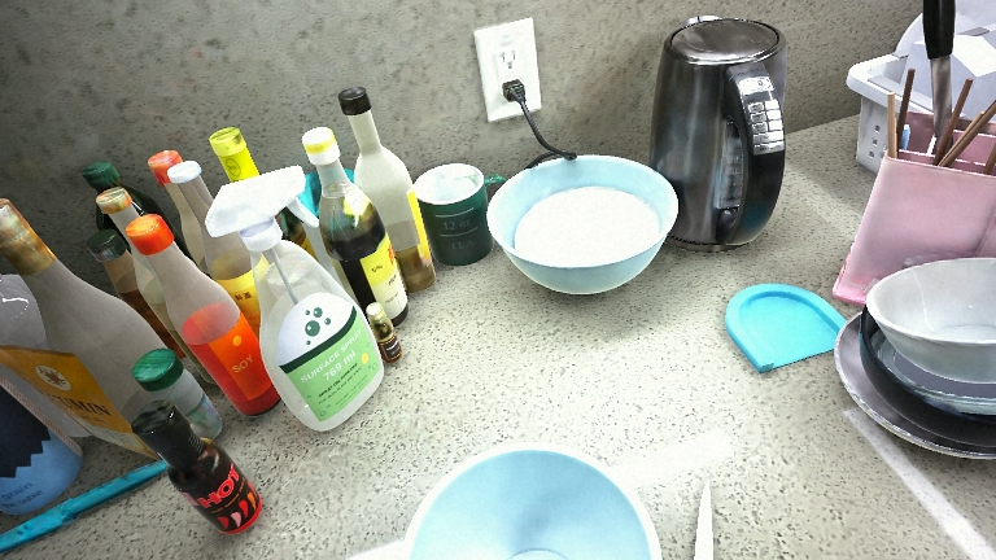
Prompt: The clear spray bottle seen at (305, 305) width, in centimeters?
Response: 10.1 cm

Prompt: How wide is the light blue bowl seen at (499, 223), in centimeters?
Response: 20.7 cm

